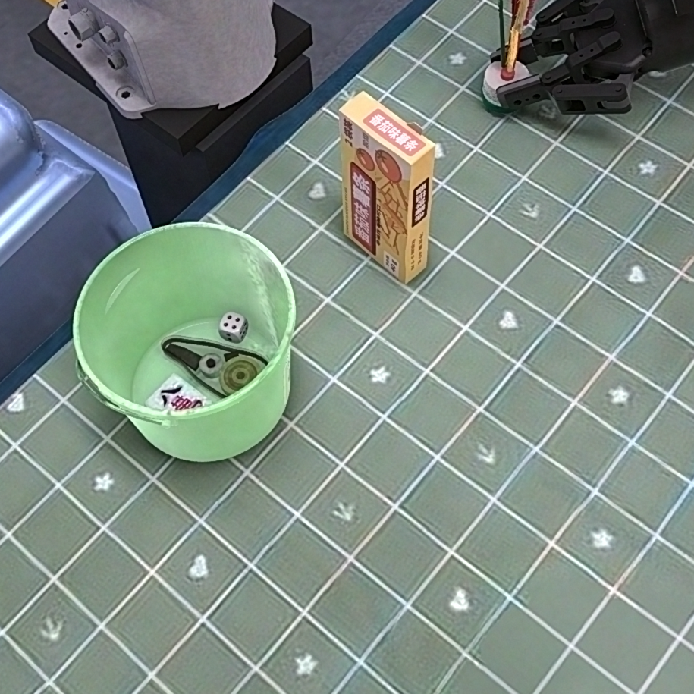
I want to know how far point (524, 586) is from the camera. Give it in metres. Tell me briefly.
Close to 0.698 m.
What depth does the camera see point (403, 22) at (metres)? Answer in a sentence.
Its depth is about 0.951 m.
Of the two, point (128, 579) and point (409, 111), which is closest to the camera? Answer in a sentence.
That's point (128, 579).
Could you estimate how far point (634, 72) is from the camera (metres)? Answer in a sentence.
It's 0.828 m away.
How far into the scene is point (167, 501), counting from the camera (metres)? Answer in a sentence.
I'd say 0.737 m.
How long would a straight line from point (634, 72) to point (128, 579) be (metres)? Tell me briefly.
About 0.550 m, straight-line.
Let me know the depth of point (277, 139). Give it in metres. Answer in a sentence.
That's 0.892 m.
